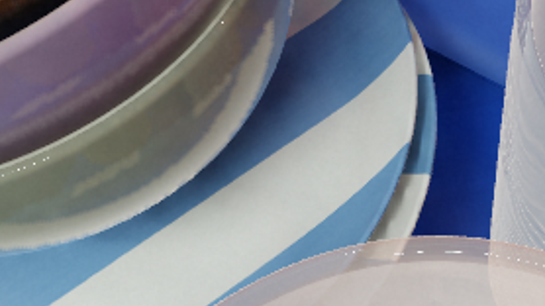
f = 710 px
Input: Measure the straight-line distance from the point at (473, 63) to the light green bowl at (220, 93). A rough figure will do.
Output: 14 cm
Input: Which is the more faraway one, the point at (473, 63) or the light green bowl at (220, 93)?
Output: the point at (473, 63)
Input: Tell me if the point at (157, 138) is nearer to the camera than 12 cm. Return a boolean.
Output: false
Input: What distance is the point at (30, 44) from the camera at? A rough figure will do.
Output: 13 cm
